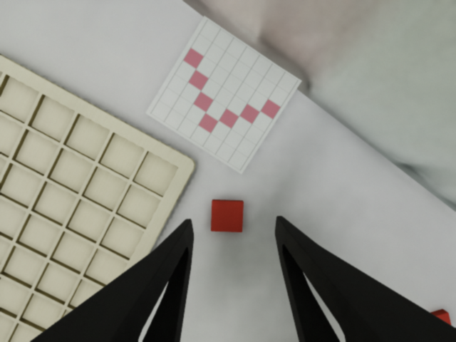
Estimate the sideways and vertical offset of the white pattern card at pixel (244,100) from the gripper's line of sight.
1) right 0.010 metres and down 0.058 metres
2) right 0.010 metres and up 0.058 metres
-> 2
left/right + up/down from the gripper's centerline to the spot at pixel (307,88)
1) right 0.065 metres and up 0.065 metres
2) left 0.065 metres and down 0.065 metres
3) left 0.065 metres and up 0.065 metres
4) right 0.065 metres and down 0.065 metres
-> 1
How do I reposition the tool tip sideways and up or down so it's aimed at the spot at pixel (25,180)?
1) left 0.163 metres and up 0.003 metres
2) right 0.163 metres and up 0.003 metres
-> 1
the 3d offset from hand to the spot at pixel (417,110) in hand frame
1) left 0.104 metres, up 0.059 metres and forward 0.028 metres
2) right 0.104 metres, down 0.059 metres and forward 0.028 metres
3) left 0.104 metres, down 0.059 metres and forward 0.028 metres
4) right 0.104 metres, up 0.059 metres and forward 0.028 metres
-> 4
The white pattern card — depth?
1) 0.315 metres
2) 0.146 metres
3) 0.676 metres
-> 2
